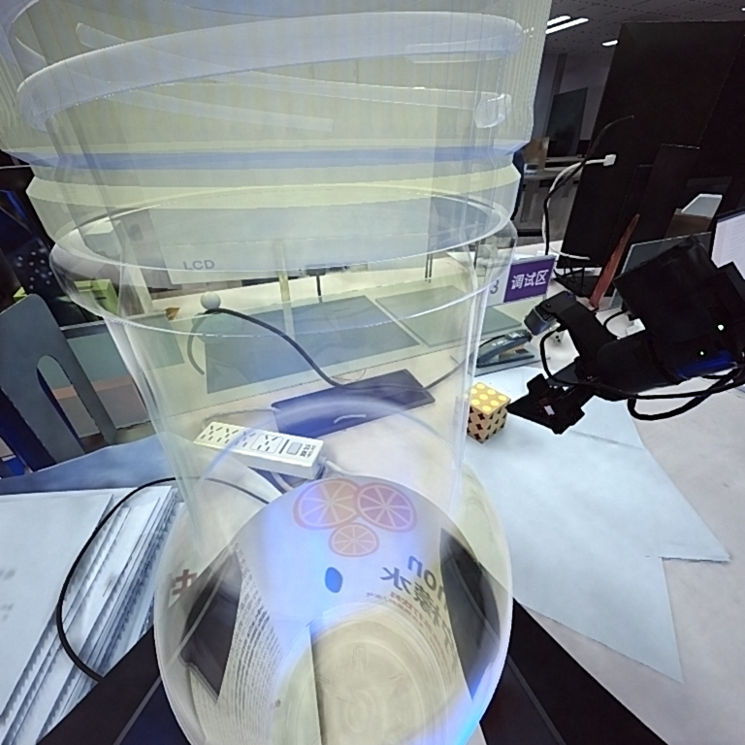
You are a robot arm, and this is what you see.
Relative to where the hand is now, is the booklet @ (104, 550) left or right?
Looks like left.

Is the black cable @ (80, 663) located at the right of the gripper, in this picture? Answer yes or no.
No.

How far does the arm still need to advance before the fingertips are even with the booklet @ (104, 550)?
Looks like 17.2cm.

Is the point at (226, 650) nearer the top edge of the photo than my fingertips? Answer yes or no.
No.

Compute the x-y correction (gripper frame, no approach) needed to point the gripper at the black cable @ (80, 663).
Shift 18.8cm left and 19.5cm down.

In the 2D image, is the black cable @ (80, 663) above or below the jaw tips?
The black cable @ (80, 663) appears below the jaw tips in the 2D image.

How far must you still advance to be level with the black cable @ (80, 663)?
8.9cm.

